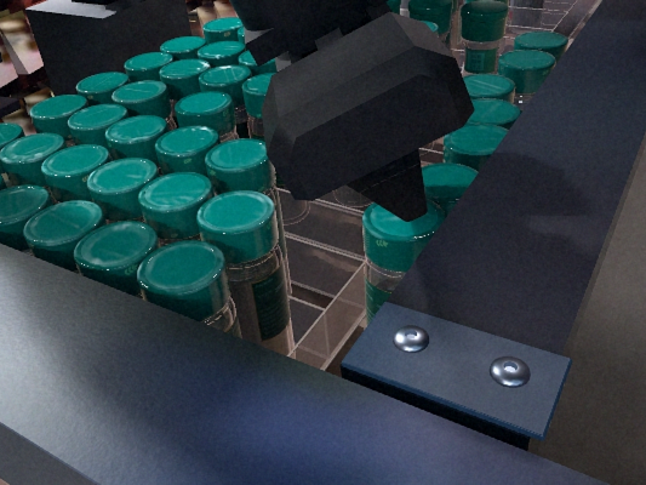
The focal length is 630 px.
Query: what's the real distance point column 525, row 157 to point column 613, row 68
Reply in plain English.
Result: 13.4 cm or so.
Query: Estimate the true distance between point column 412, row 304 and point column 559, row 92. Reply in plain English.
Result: That's roughly 21.3 cm.
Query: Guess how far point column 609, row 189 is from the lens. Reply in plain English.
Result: 29.4 cm from the camera.
